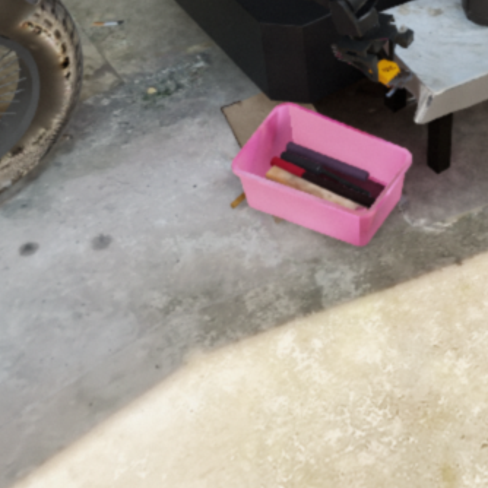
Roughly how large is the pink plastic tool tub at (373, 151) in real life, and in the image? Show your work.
Real span ≈ 31.5 cm
Edges: (245, 144), (395, 204)
Span in the image = √((395 − 245)² + (204 − 144)²) = 162 px
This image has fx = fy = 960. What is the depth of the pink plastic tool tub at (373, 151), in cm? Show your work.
Distance = focal length × real span ÷ span in the image = 960 × 31.5 ÷ 162 = 186.7 cm
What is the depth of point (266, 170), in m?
1.960
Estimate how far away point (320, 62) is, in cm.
201.9
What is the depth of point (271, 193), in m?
1.839
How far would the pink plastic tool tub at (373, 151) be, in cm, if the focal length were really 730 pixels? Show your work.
Distance = focal length × real span ÷ span in the image = 730 × 31.5 ÷ 162 = 141.9 cm
